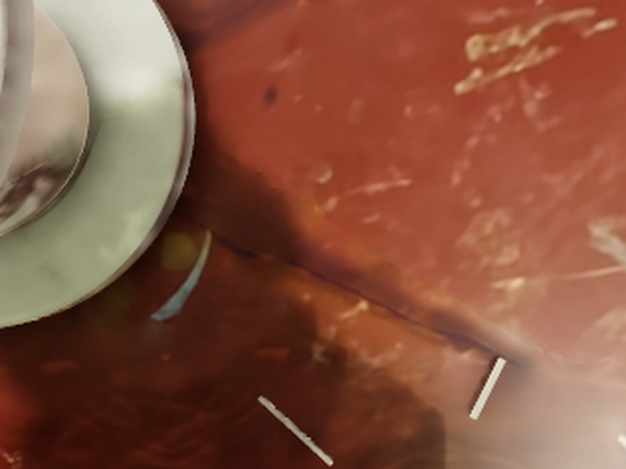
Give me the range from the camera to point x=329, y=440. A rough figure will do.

0.21 m.

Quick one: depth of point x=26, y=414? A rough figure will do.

0.22 m.

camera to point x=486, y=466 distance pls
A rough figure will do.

0.20 m.

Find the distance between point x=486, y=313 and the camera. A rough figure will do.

0.20 m.

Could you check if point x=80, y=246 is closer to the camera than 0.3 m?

Yes.

